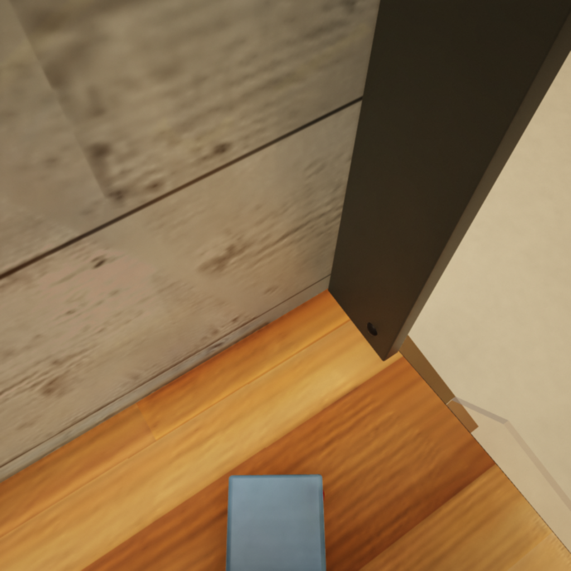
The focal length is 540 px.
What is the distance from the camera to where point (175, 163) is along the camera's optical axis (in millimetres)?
130

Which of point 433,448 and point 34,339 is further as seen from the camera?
point 433,448

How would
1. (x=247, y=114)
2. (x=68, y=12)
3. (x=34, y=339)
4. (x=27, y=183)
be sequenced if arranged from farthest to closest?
1. (x=34, y=339)
2. (x=247, y=114)
3. (x=27, y=183)
4. (x=68, y=12)

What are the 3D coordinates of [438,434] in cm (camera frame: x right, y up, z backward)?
(6.6, -6.4, -23.1)

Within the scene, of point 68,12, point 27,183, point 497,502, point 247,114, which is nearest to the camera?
point 68,12

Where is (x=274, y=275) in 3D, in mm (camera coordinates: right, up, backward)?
(-5, 4, -214)

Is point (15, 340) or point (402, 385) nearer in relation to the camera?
point (15, 340)

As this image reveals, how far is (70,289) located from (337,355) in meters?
0.134

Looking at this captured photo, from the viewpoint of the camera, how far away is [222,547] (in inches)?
8.29

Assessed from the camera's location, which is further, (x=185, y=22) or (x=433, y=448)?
(x=433, y=448)

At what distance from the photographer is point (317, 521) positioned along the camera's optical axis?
0.161m

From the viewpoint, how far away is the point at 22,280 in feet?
0.433

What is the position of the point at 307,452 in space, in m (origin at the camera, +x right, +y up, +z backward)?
(0.009, -0.071, -0.227)

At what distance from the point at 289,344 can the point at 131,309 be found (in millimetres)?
95

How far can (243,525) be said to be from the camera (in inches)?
6.30

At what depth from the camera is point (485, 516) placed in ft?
0.711

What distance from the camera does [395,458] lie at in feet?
0.743

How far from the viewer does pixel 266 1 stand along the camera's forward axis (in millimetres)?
109

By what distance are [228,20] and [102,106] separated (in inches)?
1.19

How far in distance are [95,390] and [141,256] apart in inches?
3.00

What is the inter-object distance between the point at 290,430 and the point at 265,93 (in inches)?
5.87

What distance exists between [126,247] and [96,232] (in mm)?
13

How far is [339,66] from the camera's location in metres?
0.137
